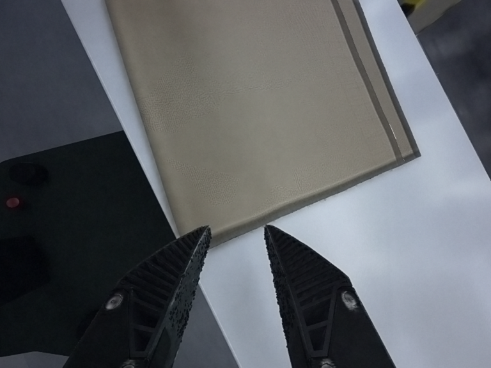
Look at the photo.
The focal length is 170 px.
[INFO] wrist-cam TCP alignment to pixel (367, 92): 21.1 centimeters right, then 8.0 centimeters up
[INFO] wrist-cam TCP alignment to pixel (263, 249): 2.6 centimeters right, then 7.8 centimeters down
[INFO] pixel (367, 92) offset from the gripper tips along pointing direction: 23.6 centimeters
